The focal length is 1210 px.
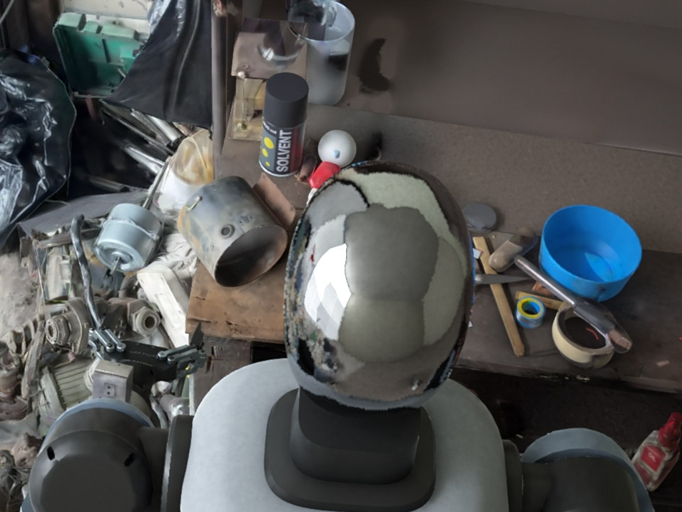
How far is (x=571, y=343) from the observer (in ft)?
5.602

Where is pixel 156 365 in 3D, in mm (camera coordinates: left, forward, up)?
(225, 1476, -133)

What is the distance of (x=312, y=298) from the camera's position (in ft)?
2.593

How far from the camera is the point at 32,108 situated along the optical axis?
2.345 metres

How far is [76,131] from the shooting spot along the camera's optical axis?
8.268 ft

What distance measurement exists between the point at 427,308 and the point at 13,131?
1695 millimetres

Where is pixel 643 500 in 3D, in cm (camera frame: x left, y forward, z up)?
(-27.0, 108.2, -21.9)

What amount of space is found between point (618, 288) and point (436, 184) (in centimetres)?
100.6

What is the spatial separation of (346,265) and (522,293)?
3.447 feet

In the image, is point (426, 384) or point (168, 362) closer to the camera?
point (426, 384)

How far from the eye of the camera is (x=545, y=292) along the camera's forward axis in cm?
179.5

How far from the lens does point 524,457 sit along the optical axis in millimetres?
1073

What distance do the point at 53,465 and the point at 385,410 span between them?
0.303 metres

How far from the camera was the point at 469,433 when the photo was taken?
39.37 inches

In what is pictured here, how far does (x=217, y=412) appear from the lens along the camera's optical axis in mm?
996

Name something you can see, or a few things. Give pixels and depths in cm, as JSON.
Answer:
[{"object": "grey metal cylinder", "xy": [240, 214], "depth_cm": 166.7}, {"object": "blue plastic tub", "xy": [574, 240], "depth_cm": 185.8}]

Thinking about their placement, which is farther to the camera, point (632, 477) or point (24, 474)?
point (24, 474)
